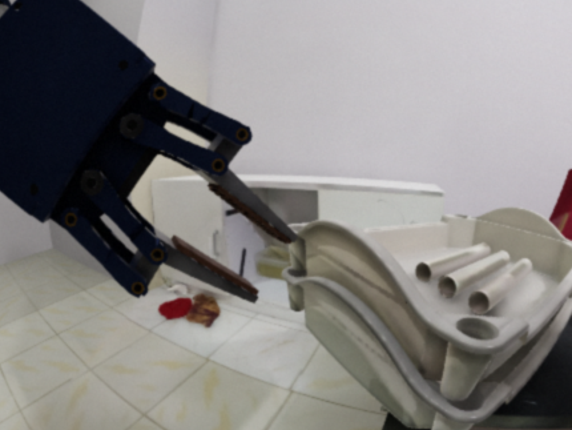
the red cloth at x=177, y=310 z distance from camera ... 107 centimetres.
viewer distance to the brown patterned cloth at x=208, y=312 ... 109 centimetres.
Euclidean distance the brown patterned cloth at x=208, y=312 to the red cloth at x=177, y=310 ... 13 centimetres.
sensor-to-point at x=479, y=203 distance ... 103 centimetres.
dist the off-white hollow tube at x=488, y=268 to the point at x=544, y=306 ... 17 centimetres.
